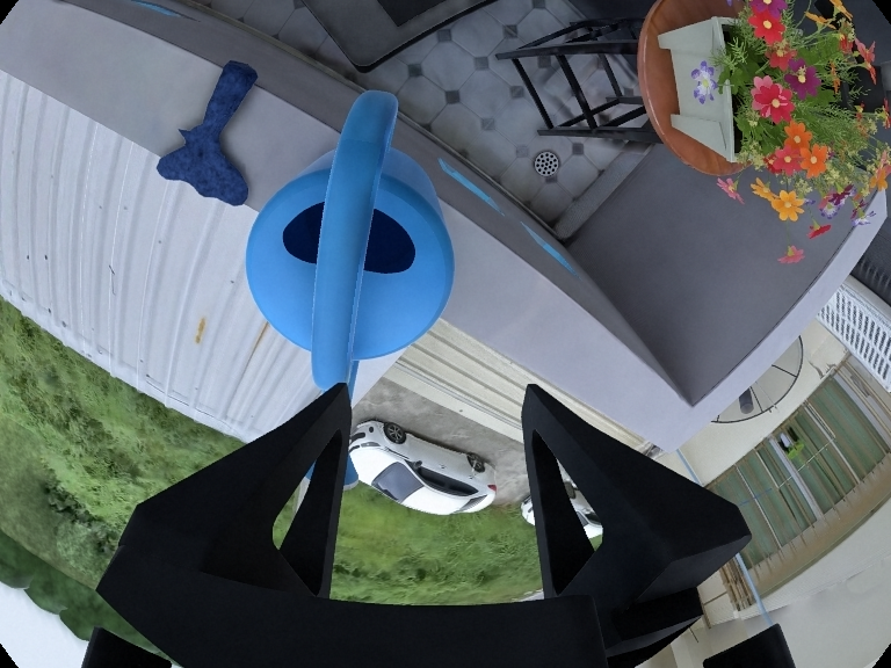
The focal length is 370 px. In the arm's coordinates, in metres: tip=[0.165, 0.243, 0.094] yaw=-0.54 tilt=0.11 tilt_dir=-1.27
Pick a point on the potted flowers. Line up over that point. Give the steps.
Potted flowers: at (761, 99)
Spot straight below the gripper: (421, 253)
Error right in the image: about 0.266 m
Error up in the image: about 0.136 m
Image right, in the arm's axes = (cos(yaw), sin(yaw)) = (cos(-0.54), sin(-0.54)) = (0.858, -0.514)
Image up, in the arm's axes = (-sin(yaw), cos(yaw)) = (0.514, 0.858)
Move = error right * image right + error up * image up = 0.266 * (0.858, -0.514) + 0.136 * (0.514, 0.858) = (0.298, -0.020) m
Goal = tip + move = (0.165, 0.243) + (0.298, -0.020) = (0.463, 0.223) m
Distance to move = sqrt(0.298^2 + (-0.020)^2) = 0.299 m
Lined up before the move (within 0.02 m)? 0.299 >= 0.02, so no
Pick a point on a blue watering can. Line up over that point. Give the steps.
Blue watering can: at (348, 241)
Spot straight below the gripper: (421, 253)
Error right in the image: about -0.032 m
Error up in the image: about 0.028 m
Image right, in the arm's axes = (cos(yaw), sin(yaw)) = (cos(-0.54), sin(-0.54)) = (0.858, -0.514)
Image up, in the arm's axes = (-sin(yaw), cos(yaw)) = (0.514, 0.858)
Move = error right * image right + error up * image up = -0.032 * (0.858, -0.514) + 0.028 * (0.514, 0.858) = (-0.013, 0.040) m
Goal = tip + move = (0.165, 0.243) + (-0.013, 0.040) = (0.152, 0.283) m
Distance to move = sqrt((-0.013)^2 + 0.040^2) = 0.042 m
Lined up before the move (within 0.02 m)? 0.042 >= 0.02, so no
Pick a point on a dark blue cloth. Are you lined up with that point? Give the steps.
Dark blue cloth: at (196, 154)
Spot straight below the gripper: (421, 253)
Error right in the image: about -0.195 m
Error up in the image: about 0.059 m
Image right, in the arm's axes = (cos(yaw), sin(yaw)) = (cos(-0.54), sin(-0.54)) = (0.858, -0.514)
Image up, in the arm's axes = (-sin(yaw), cos(yaw)) = (0.514, 0.858)
Move = error right * image right + error up * image up = -0.195 * (0.858, -0.514) + 0.059 * (0.514, 0.858) = (-0.137, 0.151) m
Goal = tip + move = (0.165, 0.243) + (-0.137, 0.151) = (0.028, 0.394) m
Distance to move = sqrt((-0.137)^2 + 0.151^2) = 0.204 m
Lined up (within 0.02 m)? 0.204 >= 0.02, so no
